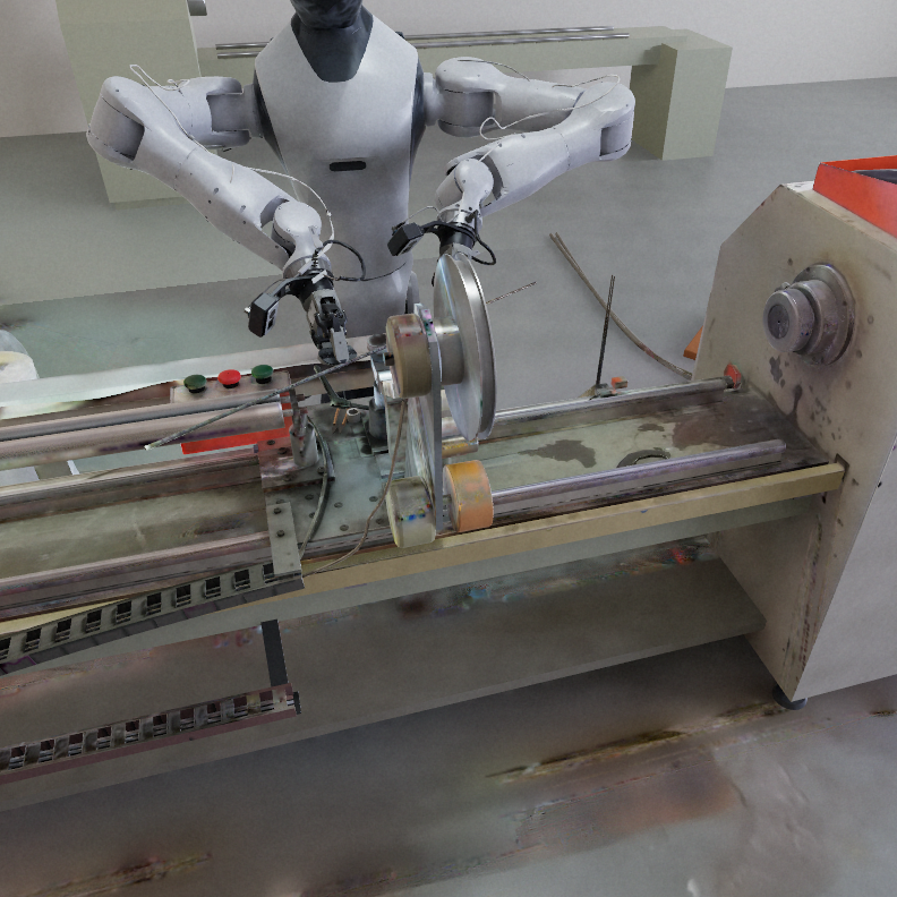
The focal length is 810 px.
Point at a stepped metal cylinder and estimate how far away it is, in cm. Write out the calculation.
Position in the image: (787, 336)
Opposite edges: (787, 289), (787, 352)
Apparent size = 352 - 289 = 63 px
Physical size ~ 11.9 cm
Depth = focal length * physical size / apparent size = 810 * 11.9 / 63 = 153.0 cm
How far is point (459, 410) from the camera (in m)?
1.099
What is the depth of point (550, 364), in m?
3.250
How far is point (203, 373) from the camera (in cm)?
170.1
